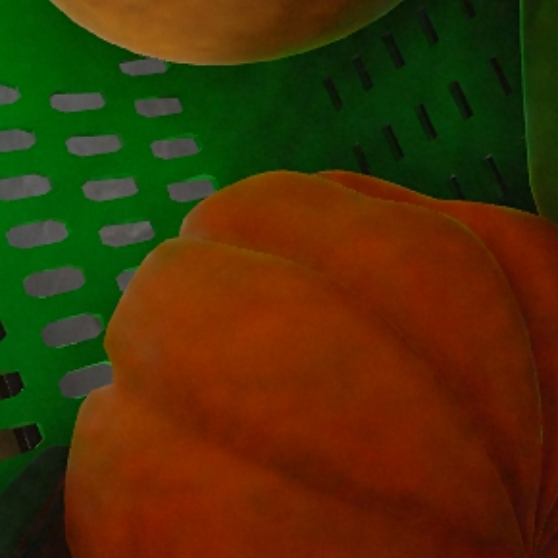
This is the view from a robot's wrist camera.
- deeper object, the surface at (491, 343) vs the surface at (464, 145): surface at (464, 145)
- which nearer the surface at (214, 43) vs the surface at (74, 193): surface at (214, 43)
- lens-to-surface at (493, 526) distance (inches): 3
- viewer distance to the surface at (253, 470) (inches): 3
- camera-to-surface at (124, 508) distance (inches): 3
